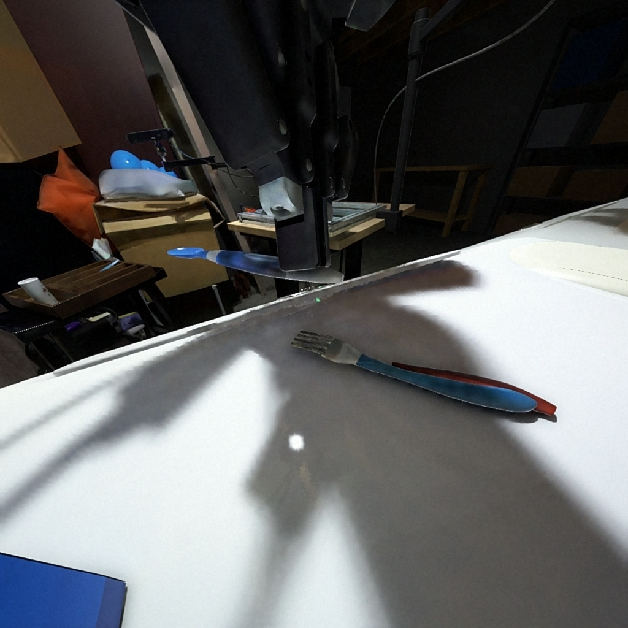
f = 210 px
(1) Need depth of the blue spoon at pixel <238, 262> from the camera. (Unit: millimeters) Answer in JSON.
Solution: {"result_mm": 131}
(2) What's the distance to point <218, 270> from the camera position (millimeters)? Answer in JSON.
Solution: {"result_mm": 1339}
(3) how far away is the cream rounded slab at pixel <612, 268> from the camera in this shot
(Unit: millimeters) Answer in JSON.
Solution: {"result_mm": 203}
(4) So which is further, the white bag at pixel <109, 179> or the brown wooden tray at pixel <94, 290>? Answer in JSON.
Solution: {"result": "white bag"}
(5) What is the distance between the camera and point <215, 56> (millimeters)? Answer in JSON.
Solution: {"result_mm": 64}
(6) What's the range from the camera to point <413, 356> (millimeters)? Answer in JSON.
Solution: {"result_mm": 134}
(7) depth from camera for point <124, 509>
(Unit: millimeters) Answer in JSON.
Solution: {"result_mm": 79}
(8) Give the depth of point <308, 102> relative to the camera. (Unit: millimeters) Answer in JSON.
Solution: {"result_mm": 87}
